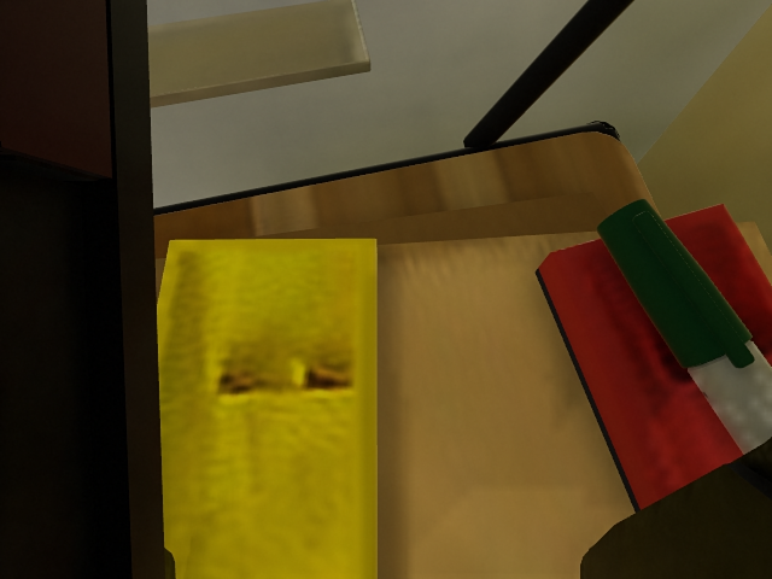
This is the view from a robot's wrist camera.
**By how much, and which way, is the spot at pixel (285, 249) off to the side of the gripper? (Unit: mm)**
left 26 mm

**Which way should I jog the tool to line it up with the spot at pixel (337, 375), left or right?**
left

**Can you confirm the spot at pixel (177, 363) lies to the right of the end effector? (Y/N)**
N

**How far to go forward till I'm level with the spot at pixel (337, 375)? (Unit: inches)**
about 1 in

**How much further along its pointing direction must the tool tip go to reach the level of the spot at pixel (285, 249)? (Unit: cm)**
about 4 cm

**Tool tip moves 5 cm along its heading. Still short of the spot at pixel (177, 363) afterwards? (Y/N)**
N

